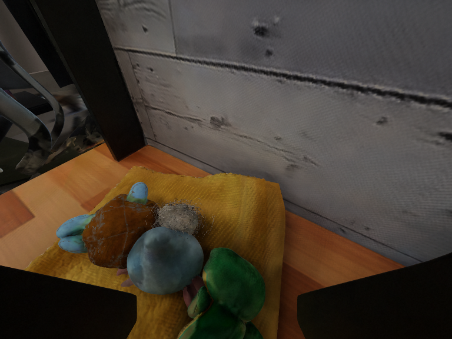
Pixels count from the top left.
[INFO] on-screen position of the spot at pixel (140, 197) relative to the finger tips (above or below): above
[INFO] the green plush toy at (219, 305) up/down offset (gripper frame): down: 1.1 cm
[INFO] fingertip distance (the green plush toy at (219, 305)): 1.7 cm
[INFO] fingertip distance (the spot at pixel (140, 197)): 8.7 cm
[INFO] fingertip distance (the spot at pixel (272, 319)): 5.3 cm
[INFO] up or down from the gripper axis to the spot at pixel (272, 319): down
